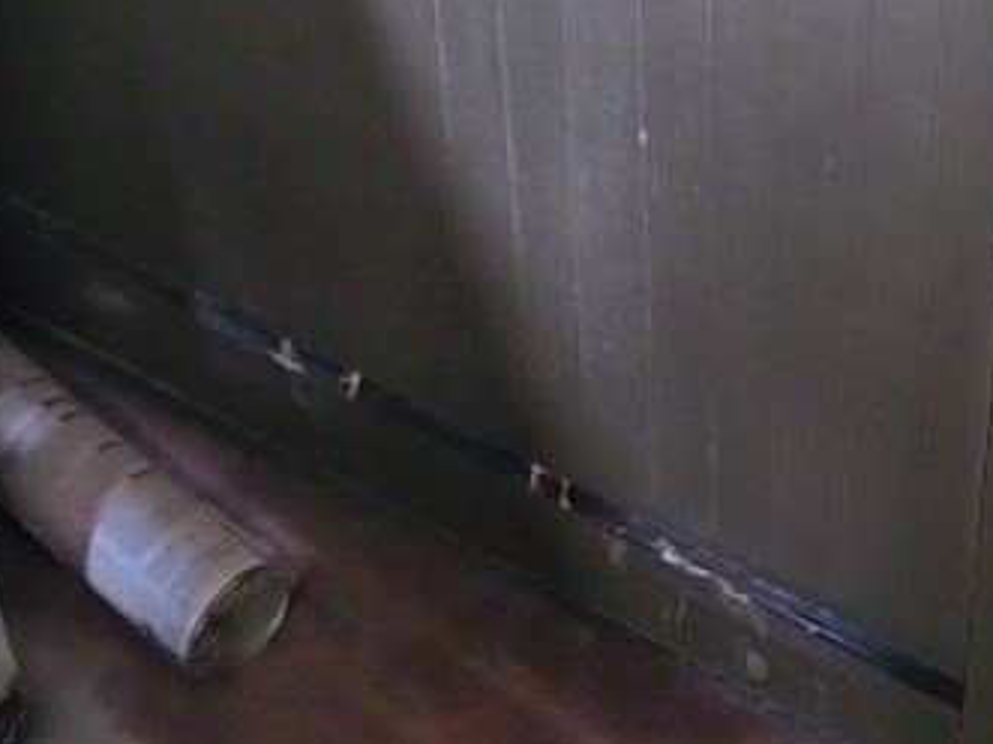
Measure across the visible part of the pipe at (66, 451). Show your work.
Actual span: about 6.0 cm
Edges: (12, 515), (96, 417)
Span in the image = sqrt((96 - 12)^2 + (515 - 417)^2) = 129 px
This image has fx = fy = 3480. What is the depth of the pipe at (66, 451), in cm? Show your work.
Depth = focal length * actual span / span in the image = 3480 * 6.0 / 129 = 161.9 cm
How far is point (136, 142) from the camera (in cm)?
157.1
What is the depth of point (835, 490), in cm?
143.2
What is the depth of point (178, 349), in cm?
165.7
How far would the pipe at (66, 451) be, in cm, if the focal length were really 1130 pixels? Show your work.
Depth = focal length * actual span / span in the image = 1130 * 6.0 / 129 = 52.6 cm
